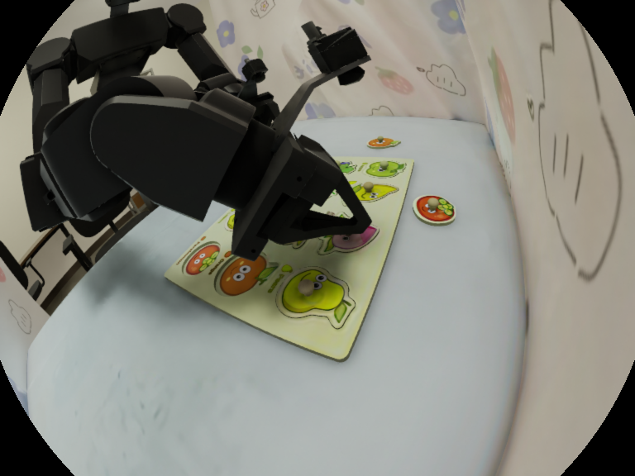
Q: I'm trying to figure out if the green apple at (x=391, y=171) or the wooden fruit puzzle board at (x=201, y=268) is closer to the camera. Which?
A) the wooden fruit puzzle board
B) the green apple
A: A
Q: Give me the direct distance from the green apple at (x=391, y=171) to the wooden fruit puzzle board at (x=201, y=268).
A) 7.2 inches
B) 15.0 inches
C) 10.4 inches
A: C
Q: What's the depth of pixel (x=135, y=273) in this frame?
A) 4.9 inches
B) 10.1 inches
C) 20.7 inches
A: B
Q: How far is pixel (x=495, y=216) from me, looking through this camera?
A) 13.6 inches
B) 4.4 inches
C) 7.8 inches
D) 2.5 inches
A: C
